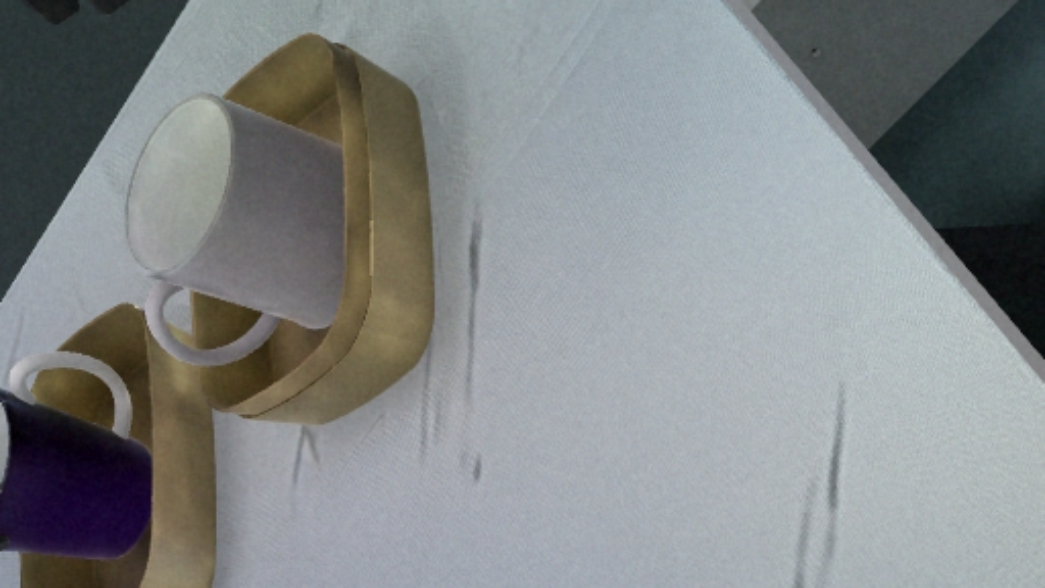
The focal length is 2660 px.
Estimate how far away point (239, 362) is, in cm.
123.8
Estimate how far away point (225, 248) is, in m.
1.156
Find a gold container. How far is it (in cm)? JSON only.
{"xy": [401, 229], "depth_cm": 118.4}
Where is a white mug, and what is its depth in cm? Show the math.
Pixel: (247, 178)
Edges: (234, 102), (234, 361)
Size in the image = 361 - 102 = 259 px
Actual size: about 12.2 cm
Distance from the camera = focal length * actual size / size in the image = 2660 * 12.2 / 259 = 125.3 cm
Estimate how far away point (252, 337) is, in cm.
121.6
